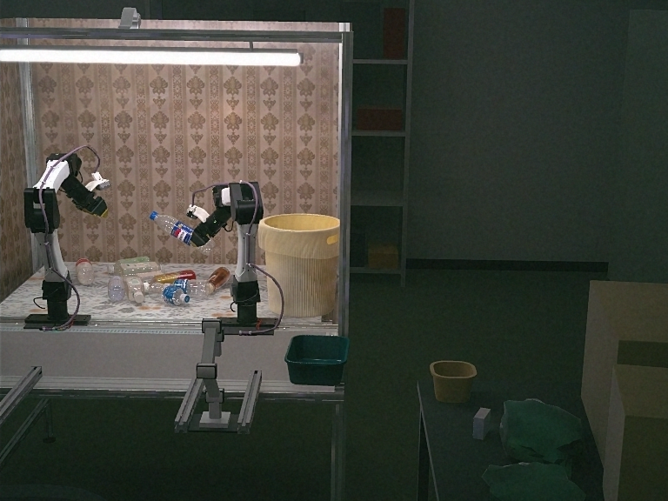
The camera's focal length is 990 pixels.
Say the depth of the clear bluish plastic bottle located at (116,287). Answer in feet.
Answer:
Approx. 11.1ft.
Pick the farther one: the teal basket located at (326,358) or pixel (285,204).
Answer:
Pixel (285,204).
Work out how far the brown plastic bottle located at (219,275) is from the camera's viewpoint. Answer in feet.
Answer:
Approx. 11.7ft.
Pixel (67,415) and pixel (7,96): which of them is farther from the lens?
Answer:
Pixel (67,415).
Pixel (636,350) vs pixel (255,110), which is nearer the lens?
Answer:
Pixel (636,350).
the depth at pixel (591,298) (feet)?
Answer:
Approx. 8.4ft.
